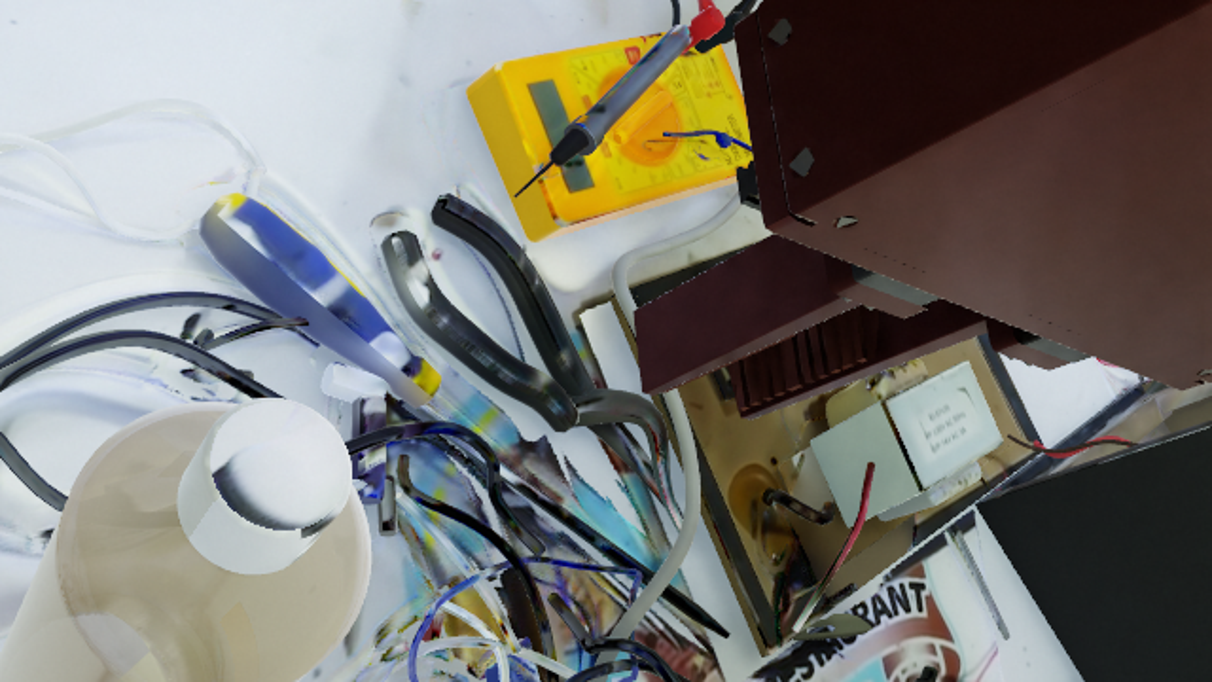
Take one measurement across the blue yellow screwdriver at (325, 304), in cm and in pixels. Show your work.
Actual size ≈ 10.0 cm
Opposite edges: (210, 207), (433, 395)
Size in pixels = √((433 − 210)² + (395 − 207)²) = 292 px
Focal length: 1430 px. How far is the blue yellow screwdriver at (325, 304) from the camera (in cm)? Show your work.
Distance from the camera = focal length × actual size / size in pixels = 1430 × 10.0 / 292 = 49.0 cm
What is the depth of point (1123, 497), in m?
0.62
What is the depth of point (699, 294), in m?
0.34
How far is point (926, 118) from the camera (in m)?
0.23
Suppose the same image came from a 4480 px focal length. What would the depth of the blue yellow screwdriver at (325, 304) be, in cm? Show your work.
Distance from the camera = focal length × actual size / size in pixels = 4480 × 10.0 / 292 = 153.4 cm
